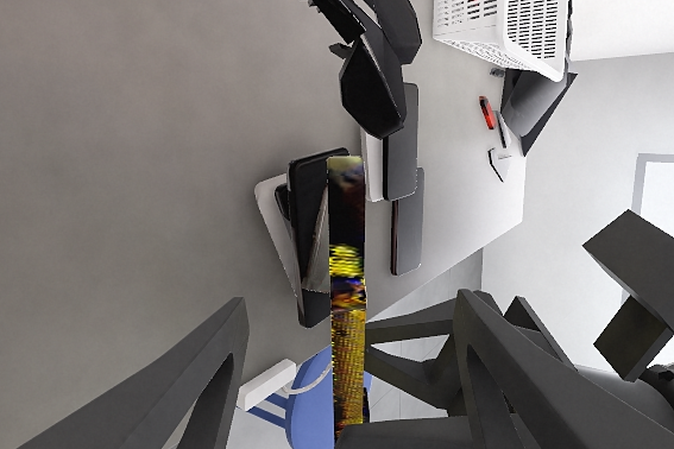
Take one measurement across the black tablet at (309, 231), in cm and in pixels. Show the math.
Actual span ≈ 16.0 cm
Edge pixels: (298, 321), (319, 152)
Apparent span = sqrt((319 - 298)^2 + (321 - 152)^2) = 170 px
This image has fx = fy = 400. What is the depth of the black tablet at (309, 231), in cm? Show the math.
Depth = focal length * actual span / apparent span = 400 * 16.0 / 170 = 37.6 cm
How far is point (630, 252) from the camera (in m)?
0.15
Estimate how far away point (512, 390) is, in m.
0.07
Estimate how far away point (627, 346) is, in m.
0.17
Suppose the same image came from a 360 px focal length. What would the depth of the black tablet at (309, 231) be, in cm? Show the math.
Depth = focal length * actual span / apparent span = 360 * 16.0 / 170 = 33.9 cm
